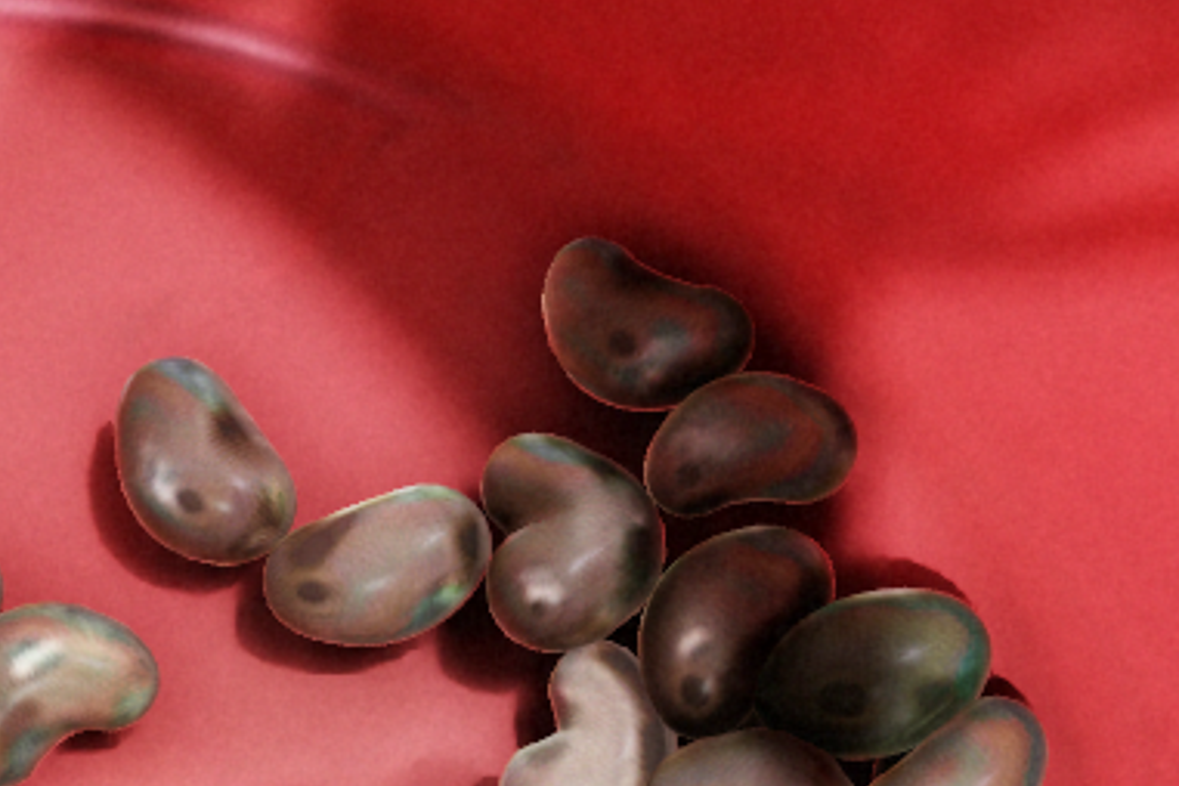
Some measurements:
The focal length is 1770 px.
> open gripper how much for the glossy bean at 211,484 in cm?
2.2 centimeters
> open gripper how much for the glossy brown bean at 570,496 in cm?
2.3 centimeters
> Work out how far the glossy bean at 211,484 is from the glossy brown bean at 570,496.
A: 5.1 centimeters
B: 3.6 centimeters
A
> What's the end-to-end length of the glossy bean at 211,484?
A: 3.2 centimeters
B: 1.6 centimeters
A
